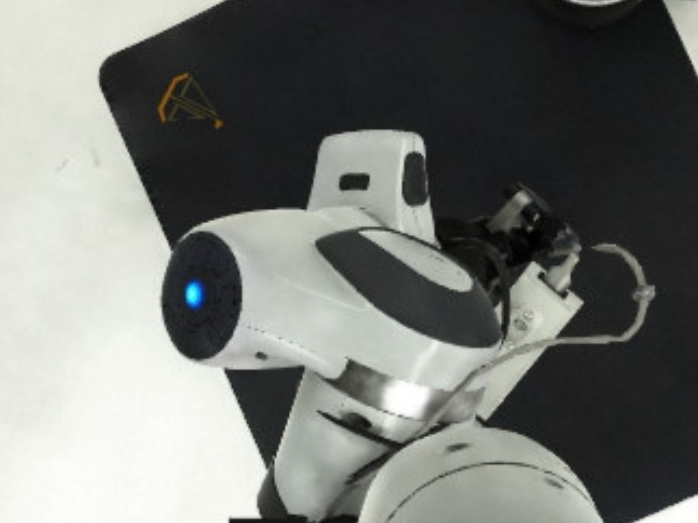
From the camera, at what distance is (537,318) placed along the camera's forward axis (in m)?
1.35

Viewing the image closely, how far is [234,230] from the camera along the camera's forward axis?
1.27 metres

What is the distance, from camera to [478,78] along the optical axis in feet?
5.28

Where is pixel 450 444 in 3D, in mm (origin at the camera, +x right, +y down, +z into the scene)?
(45, 80, 1046)

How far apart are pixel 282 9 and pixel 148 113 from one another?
0.12 metres

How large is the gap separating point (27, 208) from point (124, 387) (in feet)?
0.46

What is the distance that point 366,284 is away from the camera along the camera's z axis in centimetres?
124.8

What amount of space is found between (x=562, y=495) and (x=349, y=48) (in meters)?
0.66

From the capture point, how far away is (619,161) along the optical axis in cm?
159.9

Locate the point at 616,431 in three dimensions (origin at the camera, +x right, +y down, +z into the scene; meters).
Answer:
(0.179, 0.113, 1.590)

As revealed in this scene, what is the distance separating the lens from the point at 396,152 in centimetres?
137.1

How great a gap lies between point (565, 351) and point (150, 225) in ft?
0.96

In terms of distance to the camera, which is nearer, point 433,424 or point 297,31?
point 433,424

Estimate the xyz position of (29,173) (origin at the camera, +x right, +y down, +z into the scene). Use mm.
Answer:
(-218, -60, 1634)

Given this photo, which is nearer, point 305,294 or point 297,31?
point 305,294

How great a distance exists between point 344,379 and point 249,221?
0.341ft

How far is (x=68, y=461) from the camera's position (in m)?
1.62

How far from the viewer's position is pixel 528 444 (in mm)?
1056

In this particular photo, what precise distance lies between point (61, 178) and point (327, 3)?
21.6 centimetres

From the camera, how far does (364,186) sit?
1.38m

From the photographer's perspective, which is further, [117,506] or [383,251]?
[117,506]
